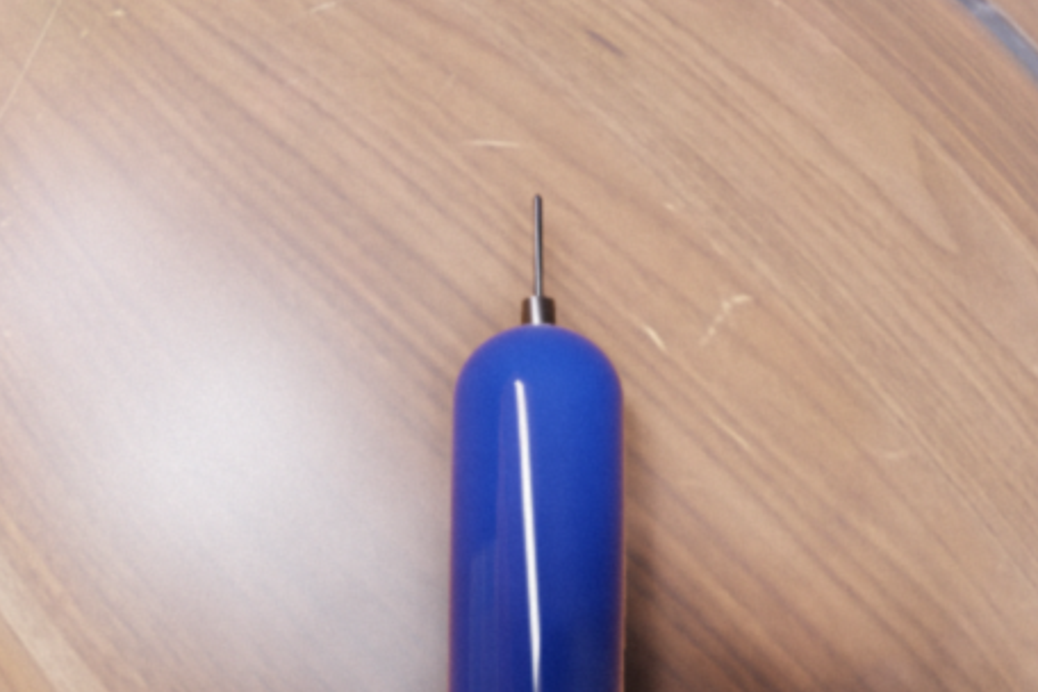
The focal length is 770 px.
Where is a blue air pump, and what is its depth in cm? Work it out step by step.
Location: (515, 488)
Endpoints: (448, 630), (623, 633)
Size in the image = √((623 − 448)² + (633 − 630)²) = 175 px
Physical size ≈ 3.4 cm
Distance = focal length × physical size / size in the image = 770 × 3.4 / 175 = 15.0 cm
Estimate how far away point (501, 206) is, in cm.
18.6
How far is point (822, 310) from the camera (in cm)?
18.6
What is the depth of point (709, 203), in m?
0.19
